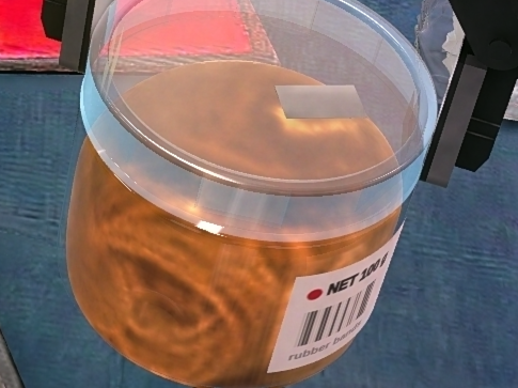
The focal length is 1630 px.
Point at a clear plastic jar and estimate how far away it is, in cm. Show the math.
Position in the image: (136, 299)
Edge pixels: (58, 224), (375, 299)
Size in the image = sqrt((375 - 58)^2 + (299 - 224)^2) = 326 px
Actual size ≈ 7.9 cm
Depth = focal length * actual size / size in the image = 1630 * 7.9 / 326 = 39.5 cm
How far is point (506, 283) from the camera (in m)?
0.609
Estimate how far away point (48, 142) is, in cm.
62.8
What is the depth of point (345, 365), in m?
0.564
